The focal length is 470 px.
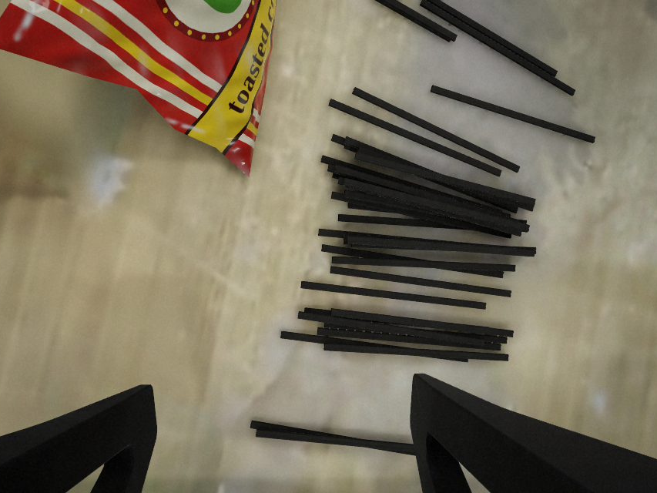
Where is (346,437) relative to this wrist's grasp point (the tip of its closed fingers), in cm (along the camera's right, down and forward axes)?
(2.2, 7.8, 17.1)

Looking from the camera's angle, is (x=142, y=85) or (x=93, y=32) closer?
(x=93, y=32)

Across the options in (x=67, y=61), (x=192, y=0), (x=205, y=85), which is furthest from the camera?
(x=205, y=85)

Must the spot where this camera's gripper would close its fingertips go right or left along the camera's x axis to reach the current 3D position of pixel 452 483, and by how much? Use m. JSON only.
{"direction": "right", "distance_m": 0.035}

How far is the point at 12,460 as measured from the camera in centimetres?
5.9

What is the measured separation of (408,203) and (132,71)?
0.548 ft

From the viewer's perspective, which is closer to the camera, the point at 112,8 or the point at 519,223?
the point at 112,8

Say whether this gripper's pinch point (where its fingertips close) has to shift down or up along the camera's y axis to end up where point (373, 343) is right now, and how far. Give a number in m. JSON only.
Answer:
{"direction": "down", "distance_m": 0.022}

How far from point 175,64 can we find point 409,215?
0.159 m

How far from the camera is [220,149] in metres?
0.259

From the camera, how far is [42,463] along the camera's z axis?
0.215ft

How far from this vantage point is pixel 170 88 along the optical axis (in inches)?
8.51

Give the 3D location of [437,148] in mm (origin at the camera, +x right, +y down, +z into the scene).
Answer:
(69, -62, 300)

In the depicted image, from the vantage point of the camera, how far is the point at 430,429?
0.095 metres

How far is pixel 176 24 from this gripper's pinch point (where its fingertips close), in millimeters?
168

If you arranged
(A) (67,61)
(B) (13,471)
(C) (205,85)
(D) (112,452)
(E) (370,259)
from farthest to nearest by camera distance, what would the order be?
(E) (370,259), (C) (205,85), (A) (67,61), (D) (112,452), (B) (13,471)

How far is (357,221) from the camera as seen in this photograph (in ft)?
0.944

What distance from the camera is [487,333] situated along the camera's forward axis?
0.991 feet

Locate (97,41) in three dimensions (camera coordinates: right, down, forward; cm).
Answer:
(-8.8, -7.8, 17.5)

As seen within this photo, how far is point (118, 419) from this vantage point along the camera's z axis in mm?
89

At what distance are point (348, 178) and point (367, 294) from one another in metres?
0.072

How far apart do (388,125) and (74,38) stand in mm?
182

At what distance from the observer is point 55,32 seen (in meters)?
0.160

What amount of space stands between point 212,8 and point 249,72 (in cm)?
4.2

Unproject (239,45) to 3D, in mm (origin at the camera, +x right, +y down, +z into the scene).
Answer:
(-45, -101, 233)

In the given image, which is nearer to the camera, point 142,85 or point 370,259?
point 142,85

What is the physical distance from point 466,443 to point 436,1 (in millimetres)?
298
